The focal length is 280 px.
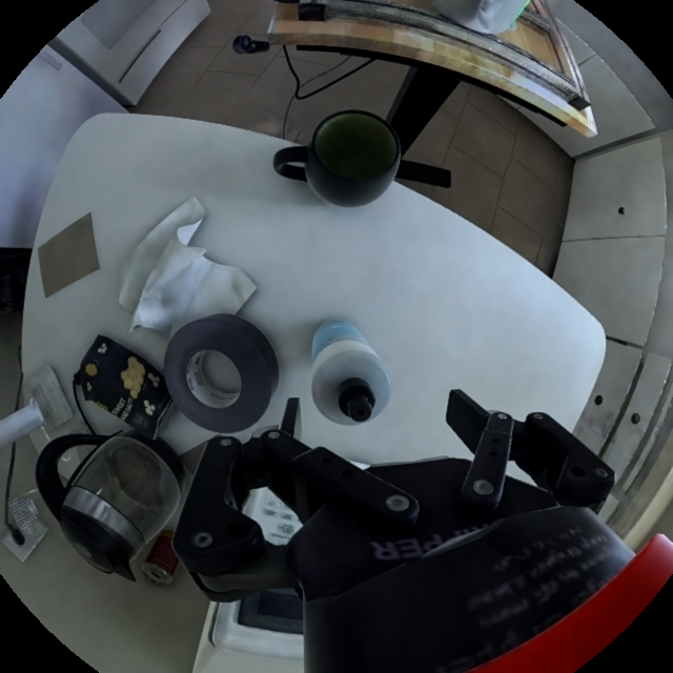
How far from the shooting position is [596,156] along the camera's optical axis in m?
0.819

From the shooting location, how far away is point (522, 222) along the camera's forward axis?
3.614 ft

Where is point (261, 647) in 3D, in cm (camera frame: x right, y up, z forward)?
(-5.2, -21.6, 10.6)

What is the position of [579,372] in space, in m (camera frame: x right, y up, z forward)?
(0.501, -0.075, 0.429)

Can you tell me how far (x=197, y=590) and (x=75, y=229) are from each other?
0.720m

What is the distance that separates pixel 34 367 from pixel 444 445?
825 mm

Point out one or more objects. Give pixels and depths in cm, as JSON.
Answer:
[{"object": "dark tape roll", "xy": [186, 394], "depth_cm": 32.8}, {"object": "dark green mug", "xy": [365, 145], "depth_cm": 30.3}, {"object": "black popcorn bag", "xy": [125, 392], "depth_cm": 31.7}, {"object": "blue bottle", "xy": [332, 354], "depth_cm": 20.8}, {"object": "white napkin", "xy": [194, 290], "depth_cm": 34.8}, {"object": "glass electric kettle", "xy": [127, 497], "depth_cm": 25.8}]

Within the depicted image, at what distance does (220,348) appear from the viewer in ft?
1.031

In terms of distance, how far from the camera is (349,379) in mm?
200

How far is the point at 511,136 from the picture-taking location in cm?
100.9

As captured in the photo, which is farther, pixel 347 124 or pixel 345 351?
pixel 347 124

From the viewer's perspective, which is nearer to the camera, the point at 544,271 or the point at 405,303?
the point at 405,303

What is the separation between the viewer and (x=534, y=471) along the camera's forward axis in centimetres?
9.8

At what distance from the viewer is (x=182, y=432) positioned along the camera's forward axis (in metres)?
0.392

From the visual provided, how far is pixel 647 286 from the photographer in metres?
0.550

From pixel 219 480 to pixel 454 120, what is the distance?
5.006 feet

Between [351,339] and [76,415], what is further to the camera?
[76,415]

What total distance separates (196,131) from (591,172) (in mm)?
1708
